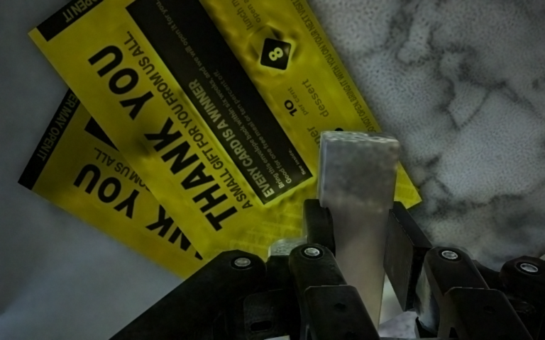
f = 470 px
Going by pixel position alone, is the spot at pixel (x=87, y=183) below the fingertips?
No.
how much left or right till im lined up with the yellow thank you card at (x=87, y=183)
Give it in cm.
Left by 11.3 cm.
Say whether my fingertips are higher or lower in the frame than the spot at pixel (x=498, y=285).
Higher.
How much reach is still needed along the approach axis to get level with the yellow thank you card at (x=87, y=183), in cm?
About 4.8 cm.
